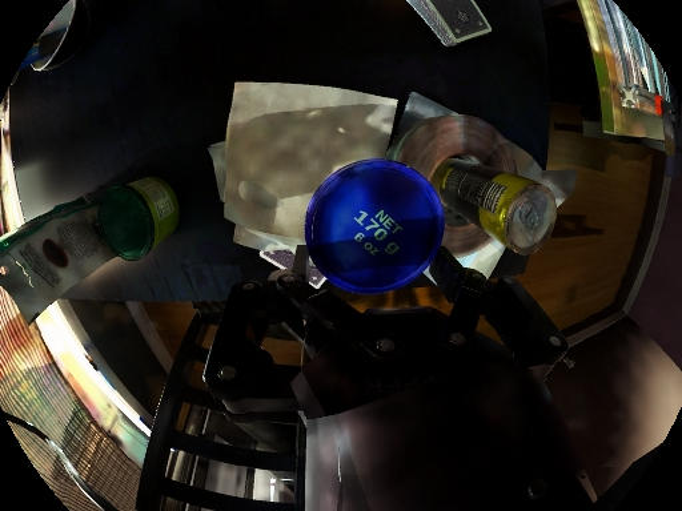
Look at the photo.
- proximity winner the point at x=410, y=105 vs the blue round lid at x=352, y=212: blue round lid at x=352, y=212
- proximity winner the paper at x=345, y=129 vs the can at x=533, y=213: can
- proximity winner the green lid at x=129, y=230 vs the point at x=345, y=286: point at x=345, y=286
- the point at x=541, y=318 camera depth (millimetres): 89
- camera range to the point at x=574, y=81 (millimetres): 604
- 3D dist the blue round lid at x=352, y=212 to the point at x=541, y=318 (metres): 0.114
